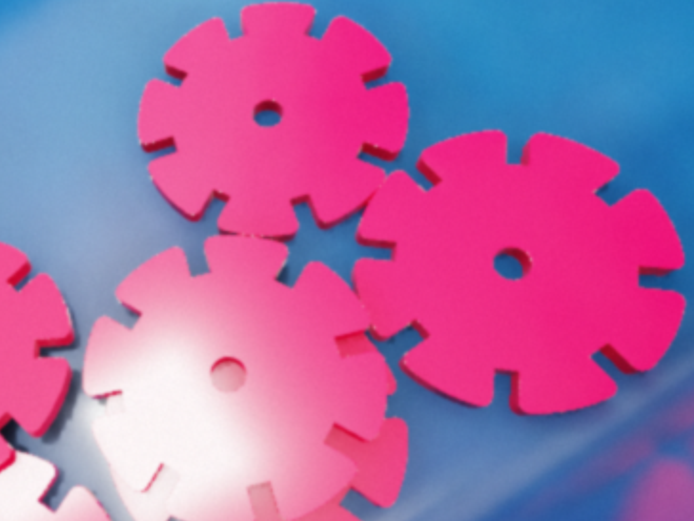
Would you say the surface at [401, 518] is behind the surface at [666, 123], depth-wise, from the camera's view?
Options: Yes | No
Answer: No
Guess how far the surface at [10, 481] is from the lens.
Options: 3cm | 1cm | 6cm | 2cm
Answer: 6cm
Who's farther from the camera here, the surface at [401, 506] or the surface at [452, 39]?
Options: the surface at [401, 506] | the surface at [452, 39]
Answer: the surface at [452, 39]
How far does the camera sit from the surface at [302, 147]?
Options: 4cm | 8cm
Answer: 8cm
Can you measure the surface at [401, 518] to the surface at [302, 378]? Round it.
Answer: 2cm.
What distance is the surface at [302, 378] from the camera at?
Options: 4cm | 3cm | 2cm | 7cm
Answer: 7cm
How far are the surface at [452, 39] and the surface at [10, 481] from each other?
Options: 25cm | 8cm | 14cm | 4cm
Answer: 8cm
